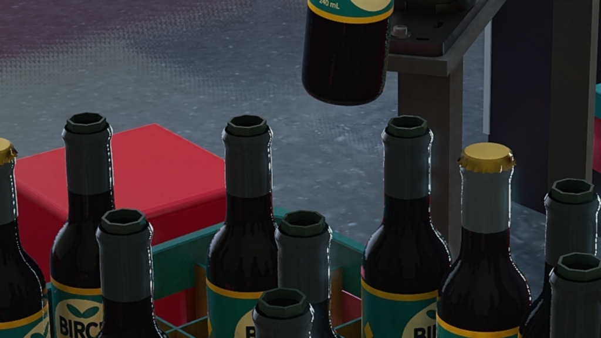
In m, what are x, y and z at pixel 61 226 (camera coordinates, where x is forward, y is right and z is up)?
(2.392, -0.281, -0.067)

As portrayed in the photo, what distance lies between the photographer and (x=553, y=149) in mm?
2240

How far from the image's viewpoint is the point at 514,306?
1.08 metres

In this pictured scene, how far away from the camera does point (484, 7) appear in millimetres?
1593

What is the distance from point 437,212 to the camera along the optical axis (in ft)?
5.30

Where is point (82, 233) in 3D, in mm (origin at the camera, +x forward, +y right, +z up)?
(1142, -123, -37)

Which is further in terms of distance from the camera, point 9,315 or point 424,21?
point 424,21

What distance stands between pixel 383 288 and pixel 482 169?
10.9 cm

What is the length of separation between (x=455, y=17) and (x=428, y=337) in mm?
451

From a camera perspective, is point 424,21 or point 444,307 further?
point 424,21

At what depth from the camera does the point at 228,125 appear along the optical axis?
1.12 metres

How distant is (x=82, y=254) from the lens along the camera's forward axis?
1139mm

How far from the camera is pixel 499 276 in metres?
1.08

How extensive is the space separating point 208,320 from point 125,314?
0.16m

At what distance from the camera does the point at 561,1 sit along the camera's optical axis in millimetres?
2174

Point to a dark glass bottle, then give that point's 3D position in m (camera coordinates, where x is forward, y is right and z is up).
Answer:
[332, 70], at (1.221, 0.019, 0.060)

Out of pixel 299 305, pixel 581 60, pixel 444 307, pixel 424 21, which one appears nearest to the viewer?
pixel 299 305

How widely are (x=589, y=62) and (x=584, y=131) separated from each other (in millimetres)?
80
